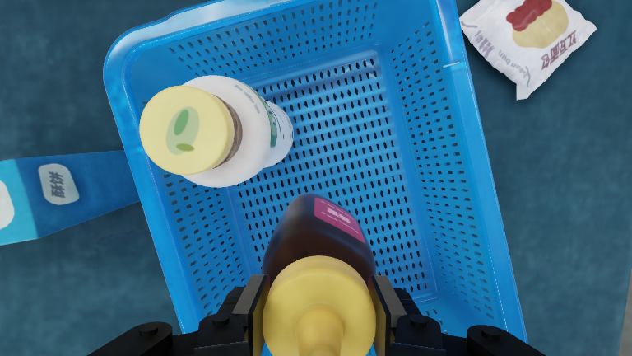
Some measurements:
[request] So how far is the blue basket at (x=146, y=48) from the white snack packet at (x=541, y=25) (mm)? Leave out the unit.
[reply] 343
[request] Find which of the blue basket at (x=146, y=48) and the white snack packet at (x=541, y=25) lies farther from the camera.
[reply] white snack packet
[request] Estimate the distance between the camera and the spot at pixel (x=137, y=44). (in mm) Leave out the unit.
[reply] 283
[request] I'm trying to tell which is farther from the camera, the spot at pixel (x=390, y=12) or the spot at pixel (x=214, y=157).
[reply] spot at pixel (x=390, y=12)
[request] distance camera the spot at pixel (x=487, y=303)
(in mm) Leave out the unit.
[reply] 319
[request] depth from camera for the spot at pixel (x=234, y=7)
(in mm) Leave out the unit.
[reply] 279
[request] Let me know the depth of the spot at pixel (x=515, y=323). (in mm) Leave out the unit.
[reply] 301
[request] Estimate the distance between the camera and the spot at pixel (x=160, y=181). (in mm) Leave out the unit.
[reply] 301
